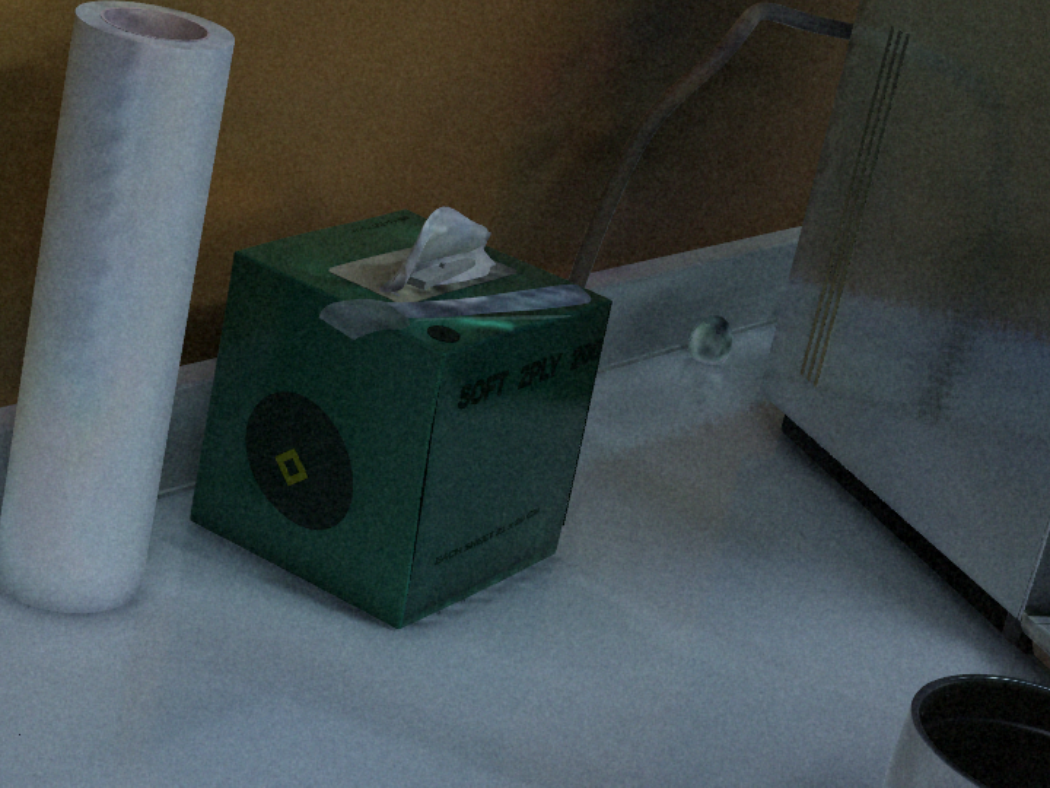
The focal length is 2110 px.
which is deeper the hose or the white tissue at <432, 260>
The hose

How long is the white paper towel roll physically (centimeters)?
~22.1 centimetres

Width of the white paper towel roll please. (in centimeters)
~5.5 centimetres

